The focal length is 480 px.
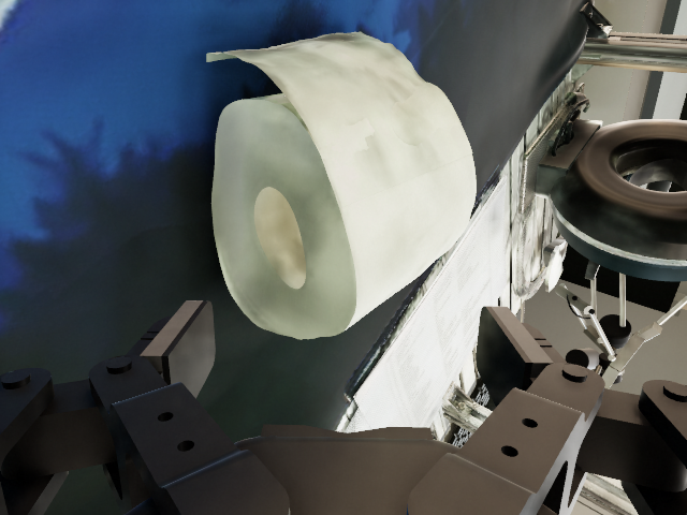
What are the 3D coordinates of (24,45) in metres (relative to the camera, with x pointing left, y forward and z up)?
(0.107, 0.160, 0.071)

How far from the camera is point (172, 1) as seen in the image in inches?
7.63

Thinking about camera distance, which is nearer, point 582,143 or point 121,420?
point 121,420

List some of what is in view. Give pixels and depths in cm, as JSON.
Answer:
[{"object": "white paper sheets", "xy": [425, 337], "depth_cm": 50.3}, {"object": "white toilet paper", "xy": [384, 200], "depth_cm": 20.2}]

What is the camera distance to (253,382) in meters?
0.310

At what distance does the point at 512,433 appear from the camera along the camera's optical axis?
7.7 cm

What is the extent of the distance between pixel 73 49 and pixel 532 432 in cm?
18.9

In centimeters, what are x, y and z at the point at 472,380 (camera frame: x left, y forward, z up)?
(-19.4, 71.6, -18.4)

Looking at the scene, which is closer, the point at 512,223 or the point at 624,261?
the point at 624,261

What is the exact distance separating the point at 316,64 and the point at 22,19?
10.5 centimetres

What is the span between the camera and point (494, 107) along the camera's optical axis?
0.471 meters

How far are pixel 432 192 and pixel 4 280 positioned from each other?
0.180m

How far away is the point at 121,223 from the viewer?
20.6 cm

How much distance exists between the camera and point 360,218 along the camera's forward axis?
0.627ft

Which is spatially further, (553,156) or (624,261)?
(553,156)

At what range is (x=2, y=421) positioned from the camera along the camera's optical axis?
8.5 cm

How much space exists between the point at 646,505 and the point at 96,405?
0.371 ft

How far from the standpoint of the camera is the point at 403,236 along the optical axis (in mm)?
213
